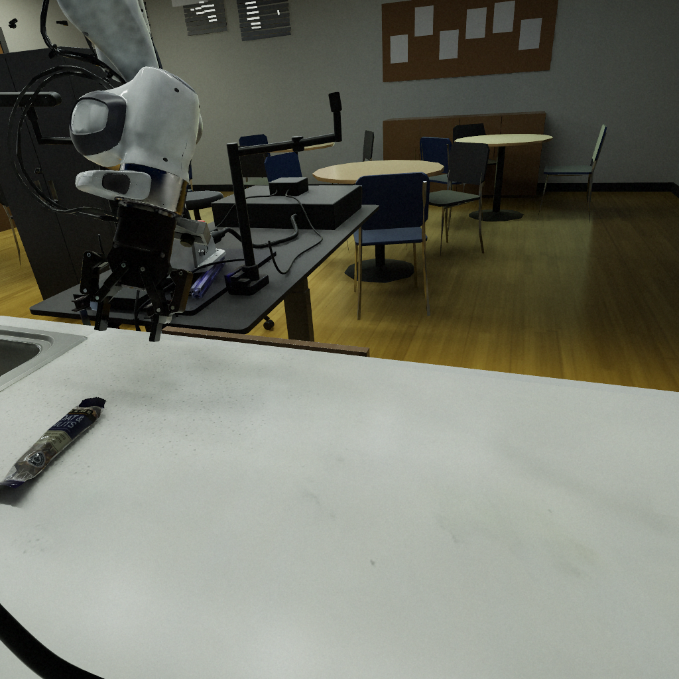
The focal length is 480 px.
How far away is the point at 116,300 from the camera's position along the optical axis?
1.11 m

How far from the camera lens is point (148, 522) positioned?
46.7cm

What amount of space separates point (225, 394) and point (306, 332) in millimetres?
1514

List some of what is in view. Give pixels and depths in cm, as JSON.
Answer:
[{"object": "wrapped snack bar", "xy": [33, 463], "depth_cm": 52.9}]

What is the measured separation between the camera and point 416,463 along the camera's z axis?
51.7cm

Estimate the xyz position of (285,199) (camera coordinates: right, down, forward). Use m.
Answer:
(-0.198, -0.514, 1.757)

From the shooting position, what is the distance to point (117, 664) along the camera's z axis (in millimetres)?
350

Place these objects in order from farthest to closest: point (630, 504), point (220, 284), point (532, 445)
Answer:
point (220, 284) > point (532, 445) > point (630, 504)

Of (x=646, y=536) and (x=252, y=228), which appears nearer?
(x=646, y=536)

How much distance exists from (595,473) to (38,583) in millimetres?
532

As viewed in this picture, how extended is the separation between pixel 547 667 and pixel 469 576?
0.262 ft

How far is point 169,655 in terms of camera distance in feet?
1.16

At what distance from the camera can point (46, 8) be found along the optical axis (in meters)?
0.74

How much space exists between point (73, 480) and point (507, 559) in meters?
0.45

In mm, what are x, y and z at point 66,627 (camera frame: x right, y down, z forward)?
(-214, 226, 377)

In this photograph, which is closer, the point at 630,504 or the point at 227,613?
the point at 227,613

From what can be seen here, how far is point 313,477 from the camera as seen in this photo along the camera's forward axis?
1.667ft

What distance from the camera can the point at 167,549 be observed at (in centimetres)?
43.7
